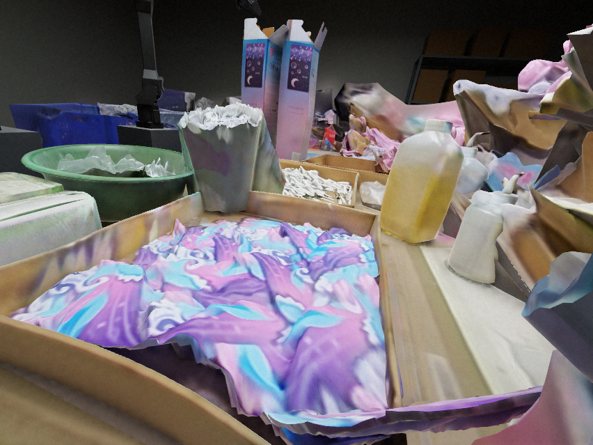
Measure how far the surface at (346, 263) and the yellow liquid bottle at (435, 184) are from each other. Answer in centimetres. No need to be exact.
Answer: 23 centimetres.
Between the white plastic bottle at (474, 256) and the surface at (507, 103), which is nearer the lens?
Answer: The white plastic bottle at (474, 256).
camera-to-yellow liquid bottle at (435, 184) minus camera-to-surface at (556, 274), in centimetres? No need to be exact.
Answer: 34 centimetres.
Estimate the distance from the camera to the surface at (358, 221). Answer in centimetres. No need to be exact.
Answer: 45 centimetres.
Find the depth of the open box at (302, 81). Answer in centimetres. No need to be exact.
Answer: 81 centimetres.
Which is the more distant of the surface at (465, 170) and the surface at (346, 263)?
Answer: The surface at (465, 170).
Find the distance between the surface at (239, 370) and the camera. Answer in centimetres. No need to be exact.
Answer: 16 centimetres.
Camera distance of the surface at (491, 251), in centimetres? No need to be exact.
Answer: 36 centimetres.
